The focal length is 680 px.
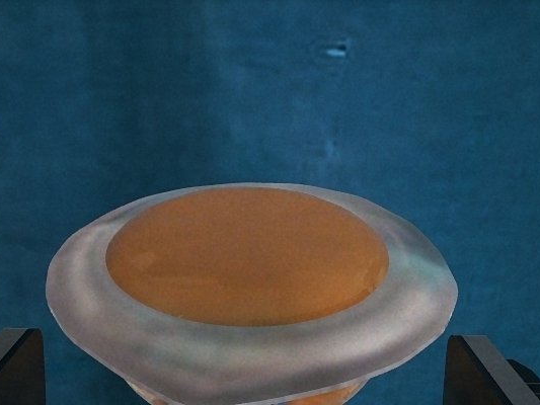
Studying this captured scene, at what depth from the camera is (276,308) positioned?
13.0cm

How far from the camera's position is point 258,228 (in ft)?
0.508

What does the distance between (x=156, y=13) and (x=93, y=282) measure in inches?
8.59

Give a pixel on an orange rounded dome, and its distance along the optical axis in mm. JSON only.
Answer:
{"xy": [187, 276], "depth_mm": 135}

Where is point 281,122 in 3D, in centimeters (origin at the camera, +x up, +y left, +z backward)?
(4.2, -0.6, -35.5)

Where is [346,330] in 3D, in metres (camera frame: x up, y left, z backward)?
(-0.024, -0.015, -0.129)

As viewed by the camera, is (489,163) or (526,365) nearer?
(489,163)

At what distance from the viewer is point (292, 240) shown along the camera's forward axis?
5.90 inches

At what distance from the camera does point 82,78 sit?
1.126 ft

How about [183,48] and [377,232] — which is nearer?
[377,232]

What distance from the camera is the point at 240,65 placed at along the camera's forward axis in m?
0.342

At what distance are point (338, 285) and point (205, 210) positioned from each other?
4.2 centimetres

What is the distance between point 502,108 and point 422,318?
0.247m

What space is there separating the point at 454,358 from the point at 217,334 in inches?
1.95

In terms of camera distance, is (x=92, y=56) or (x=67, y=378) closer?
(x=92, y=56)

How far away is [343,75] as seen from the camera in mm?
345

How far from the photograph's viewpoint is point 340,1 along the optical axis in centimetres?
32.9

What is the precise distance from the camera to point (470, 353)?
0.427 ft
